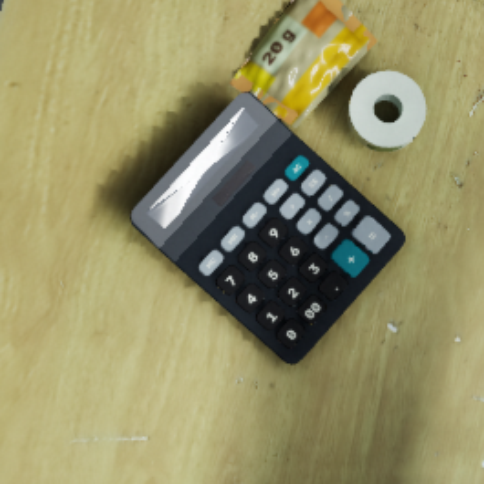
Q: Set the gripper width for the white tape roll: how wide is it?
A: 0.2 feet
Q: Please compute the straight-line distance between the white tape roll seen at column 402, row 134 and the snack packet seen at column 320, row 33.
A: 0.3 feet
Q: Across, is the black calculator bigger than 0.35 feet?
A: yes
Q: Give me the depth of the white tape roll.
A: 5.7 feet
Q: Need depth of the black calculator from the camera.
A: 5.6 feet
